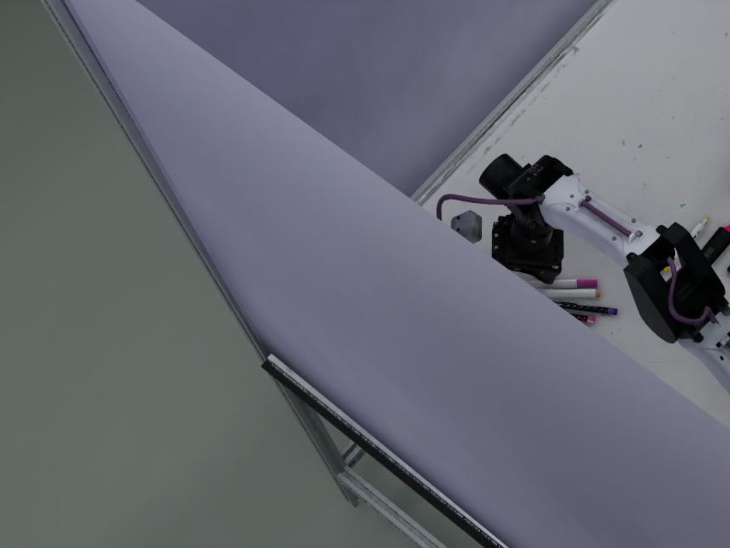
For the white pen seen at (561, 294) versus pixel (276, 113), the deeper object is the white pen seen at (561, 294).
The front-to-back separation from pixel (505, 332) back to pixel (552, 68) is 109 centimeters.
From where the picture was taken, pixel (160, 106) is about 166 centimeters away.
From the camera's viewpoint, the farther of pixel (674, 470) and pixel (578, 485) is pixel (578, 485).
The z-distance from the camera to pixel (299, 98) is 202 centimeters.
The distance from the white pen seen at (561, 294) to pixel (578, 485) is 69 centimeters.
